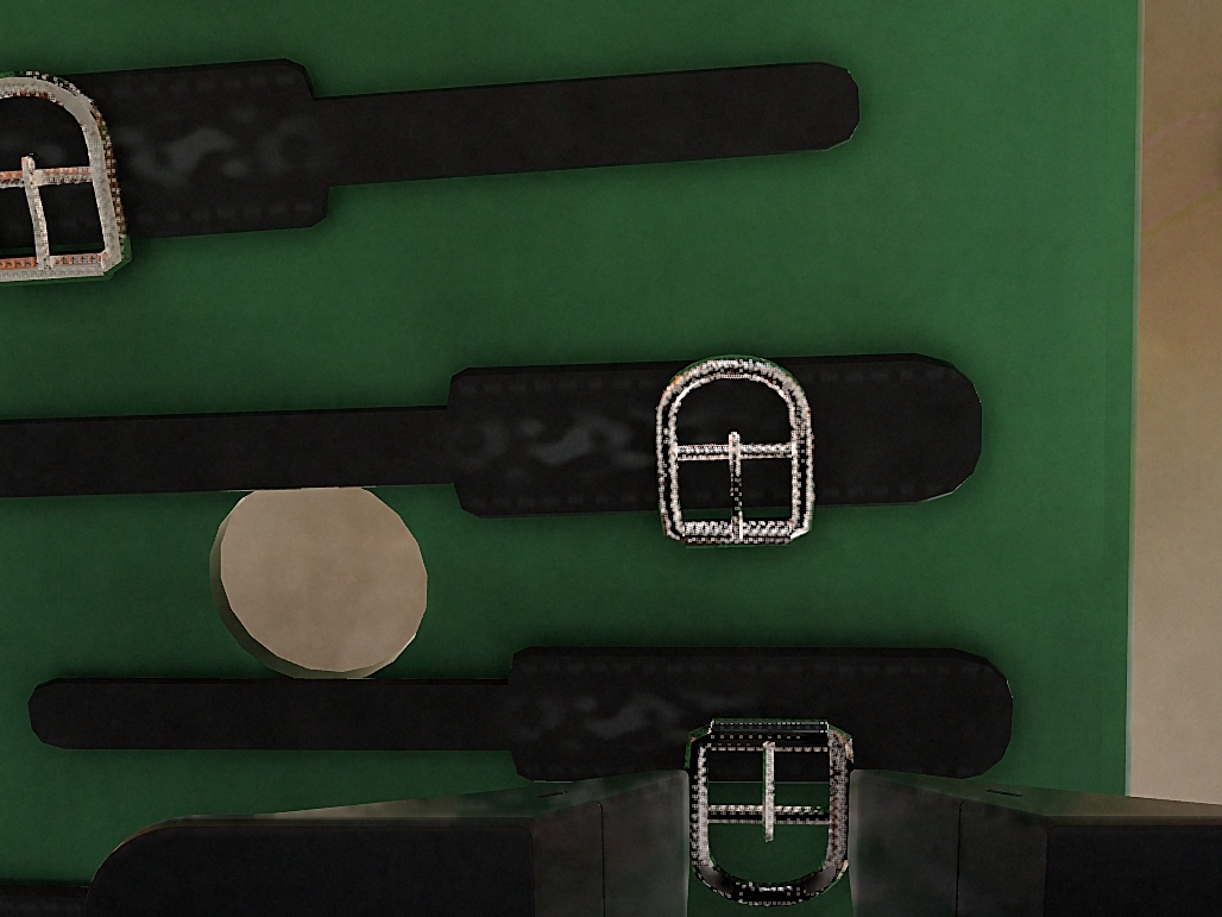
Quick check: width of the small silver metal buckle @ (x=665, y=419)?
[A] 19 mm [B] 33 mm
A
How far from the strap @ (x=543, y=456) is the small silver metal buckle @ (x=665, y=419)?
16 mm
